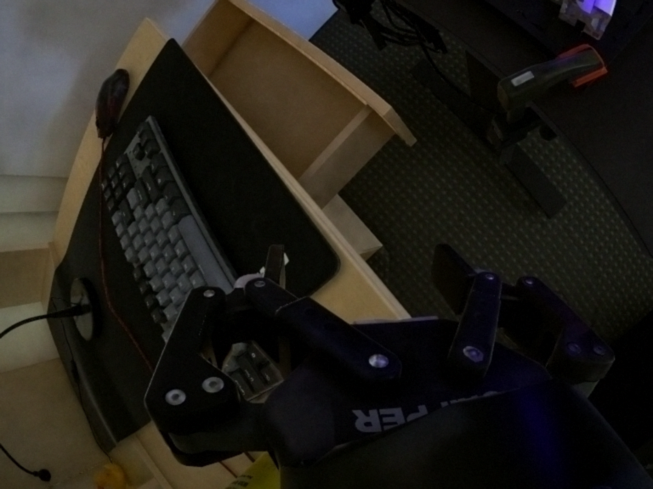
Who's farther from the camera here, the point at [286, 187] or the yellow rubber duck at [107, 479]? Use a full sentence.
Of the two, the point at [286, 187] and the yellow rubber duck at [107, 479], the farther is the yellow rubber duck at [107, 479].
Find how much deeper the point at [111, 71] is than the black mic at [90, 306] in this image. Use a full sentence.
The difference in camera distance, the point at [111, 71] minus the black mic at [90, 306], is 23.1 centimetres.
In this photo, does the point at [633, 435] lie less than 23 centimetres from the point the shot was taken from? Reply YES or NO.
NO.
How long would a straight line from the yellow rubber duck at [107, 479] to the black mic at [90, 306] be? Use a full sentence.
The actual distance between the yellow rubber duck at [107, 479] and the black mic at [90, 306] is close to 44.8 centimetres.
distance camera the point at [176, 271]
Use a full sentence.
As far as I can tell, the point at [176, 271] is 31.0 centimetres from the camera.
